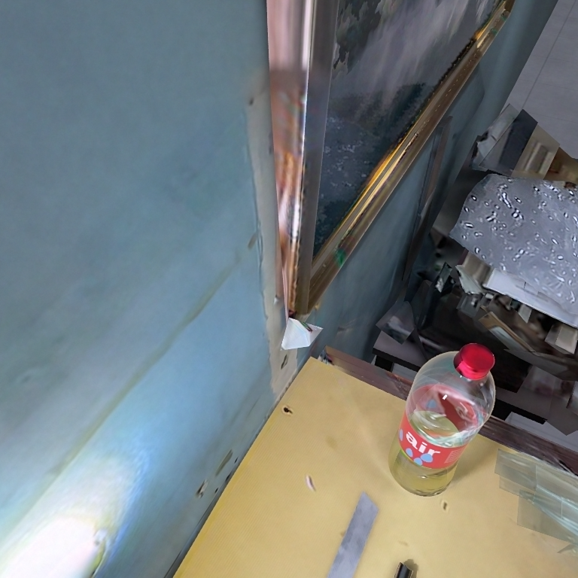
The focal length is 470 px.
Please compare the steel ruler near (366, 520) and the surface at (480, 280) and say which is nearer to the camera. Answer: the steel ruler near (366, 520)
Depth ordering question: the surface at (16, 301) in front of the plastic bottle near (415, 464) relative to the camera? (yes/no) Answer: yes
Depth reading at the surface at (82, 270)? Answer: about 27 cm
